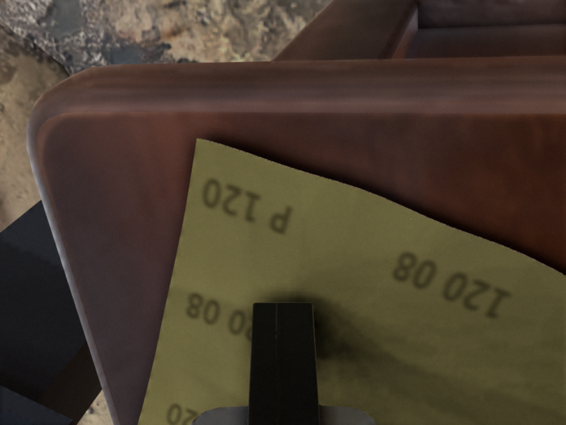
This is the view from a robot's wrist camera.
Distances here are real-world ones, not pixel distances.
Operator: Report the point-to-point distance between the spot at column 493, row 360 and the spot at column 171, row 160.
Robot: 8.3 centimeters.
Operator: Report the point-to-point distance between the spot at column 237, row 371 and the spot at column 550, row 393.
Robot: 7.5 centimeters.
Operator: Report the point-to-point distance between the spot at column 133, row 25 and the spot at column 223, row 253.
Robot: 56.7 centimeters.
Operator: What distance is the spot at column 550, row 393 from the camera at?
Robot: 14.8 centimeters.
